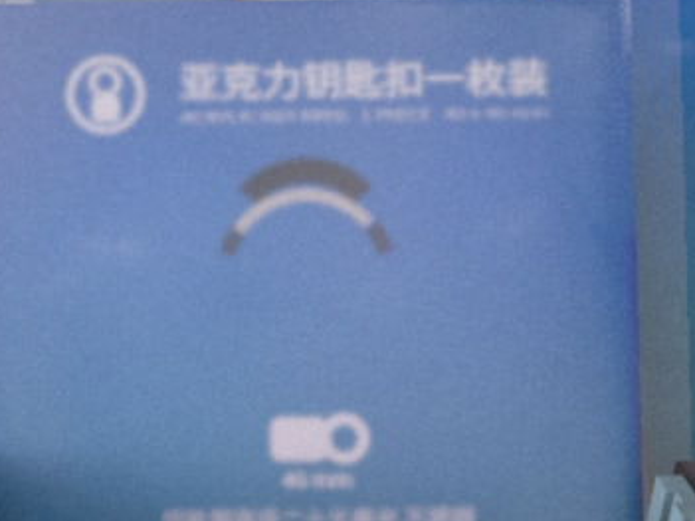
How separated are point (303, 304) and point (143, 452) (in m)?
0.026

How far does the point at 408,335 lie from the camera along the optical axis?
0.304ft

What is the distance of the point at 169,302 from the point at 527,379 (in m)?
0.044

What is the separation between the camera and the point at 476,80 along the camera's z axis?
0.093m

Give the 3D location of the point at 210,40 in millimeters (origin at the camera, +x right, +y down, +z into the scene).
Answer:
(-17, -27, 91)

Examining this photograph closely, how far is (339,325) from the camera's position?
9.2 centimetres

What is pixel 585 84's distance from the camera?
0.093 meters

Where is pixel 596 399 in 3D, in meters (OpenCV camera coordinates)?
(0.030, 0.017, 0.094)

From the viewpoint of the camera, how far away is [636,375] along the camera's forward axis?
9.4 cm

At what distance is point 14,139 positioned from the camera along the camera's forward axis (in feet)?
0.296

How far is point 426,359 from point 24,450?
5.0cm

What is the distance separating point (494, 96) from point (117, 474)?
0.065 m

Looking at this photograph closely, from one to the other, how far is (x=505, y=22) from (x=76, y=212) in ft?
0.188

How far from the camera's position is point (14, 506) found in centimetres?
9.1

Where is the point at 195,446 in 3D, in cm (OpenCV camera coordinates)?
(-1.8, 2.2, 9.2)

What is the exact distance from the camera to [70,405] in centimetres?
9.1

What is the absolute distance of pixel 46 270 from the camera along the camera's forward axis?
0.090 metres
